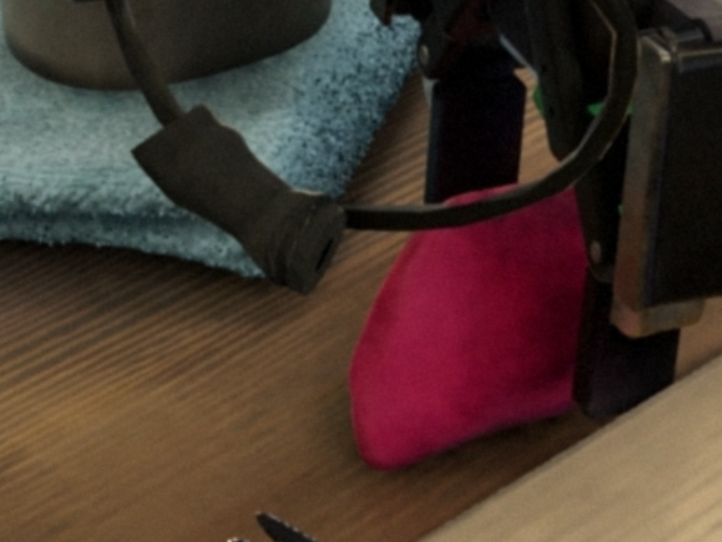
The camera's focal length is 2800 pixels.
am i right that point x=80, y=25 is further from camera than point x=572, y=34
yes

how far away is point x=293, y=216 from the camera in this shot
approx. 50.1 cm

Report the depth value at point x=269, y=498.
approx. 64.4 cm

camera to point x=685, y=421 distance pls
approx. 45.0 cm

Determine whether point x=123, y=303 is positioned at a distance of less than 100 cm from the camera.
yes

